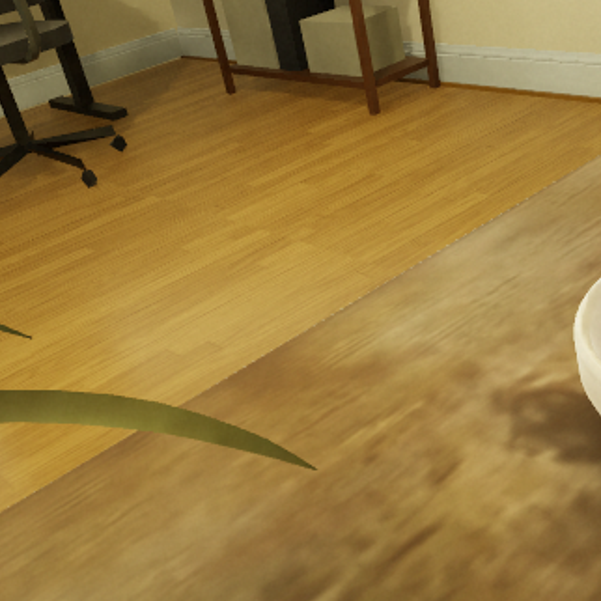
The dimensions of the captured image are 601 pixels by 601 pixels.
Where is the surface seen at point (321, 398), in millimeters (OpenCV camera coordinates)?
(6, 28, 255)

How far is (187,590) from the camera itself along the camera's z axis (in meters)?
0.20

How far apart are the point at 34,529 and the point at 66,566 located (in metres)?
0.02

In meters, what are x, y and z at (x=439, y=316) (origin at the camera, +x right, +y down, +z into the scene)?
(0.045, 0.005, 0.282)

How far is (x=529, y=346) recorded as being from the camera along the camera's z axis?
254mm

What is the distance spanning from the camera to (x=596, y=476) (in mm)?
198

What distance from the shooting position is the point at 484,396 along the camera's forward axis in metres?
0.24

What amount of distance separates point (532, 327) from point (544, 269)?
0.04 meters

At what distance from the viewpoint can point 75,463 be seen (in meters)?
1.66

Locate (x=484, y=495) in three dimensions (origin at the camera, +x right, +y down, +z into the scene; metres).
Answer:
(0.043, 0.046, 0.201)

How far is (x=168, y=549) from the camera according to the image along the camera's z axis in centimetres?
21.2

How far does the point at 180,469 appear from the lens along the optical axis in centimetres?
24.0

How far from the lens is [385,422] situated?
237mm

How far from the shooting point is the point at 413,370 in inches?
10.11
